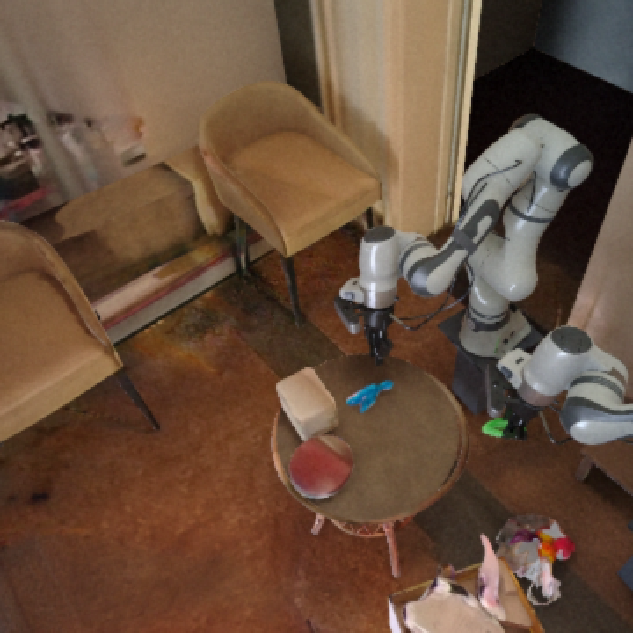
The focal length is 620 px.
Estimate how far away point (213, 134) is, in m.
2.176
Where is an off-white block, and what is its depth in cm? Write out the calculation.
Pixel: (315, 401)
Endpoints: (291, 375), (324, 432)
Size in the image = sqrt((324 - 291)^2 + (432 - 375)^2) = 66 px
Physical size ≈ 16.1 cm
Distance from the camera = focal length * physical size / size in the image = 620 * 16.1 / 66 = 151.2 cm
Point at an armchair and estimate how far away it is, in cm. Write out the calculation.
Pixel: (287, 171)
Endpoints: (235, 238), (338, 128)
Size in the image = sqrt((338 - 235)^2 + (238 - 128)^2) = 151 px
Physical size ≈ 58.5 cm
Distance from the camera = focal length * physical size / size in the image = 620 * 58.5 / 151 = 240.2 cm
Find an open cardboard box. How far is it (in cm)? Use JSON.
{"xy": [514, 595], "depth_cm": 119.8}
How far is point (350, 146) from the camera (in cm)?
218.2
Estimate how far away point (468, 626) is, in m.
1.152
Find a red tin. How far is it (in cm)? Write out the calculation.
Pixel: (327, 470)
Endpoints: (290, 474), (353, 459)
Size in the image = sqrt((353 - 290)^2 + (474 - 459)^2) = 65 px
Physical size ≈ 14.9 cm
Distance from the camera = focal length * physical size / size in the image = 620 * 14.9 / 65 = 142.1 cm
